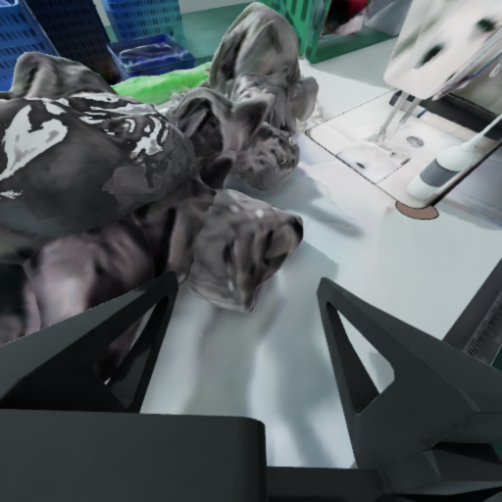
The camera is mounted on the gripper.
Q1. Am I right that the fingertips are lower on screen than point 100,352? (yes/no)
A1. no

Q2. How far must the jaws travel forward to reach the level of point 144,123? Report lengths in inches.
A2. 1.5in

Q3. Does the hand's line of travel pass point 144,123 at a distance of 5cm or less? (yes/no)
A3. no

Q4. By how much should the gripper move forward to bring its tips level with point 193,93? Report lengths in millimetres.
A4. 118mm

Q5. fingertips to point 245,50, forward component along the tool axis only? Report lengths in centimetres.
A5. 20.8cm

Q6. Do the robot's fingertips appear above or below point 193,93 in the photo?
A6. below

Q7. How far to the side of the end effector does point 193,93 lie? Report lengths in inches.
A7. 1.9in left

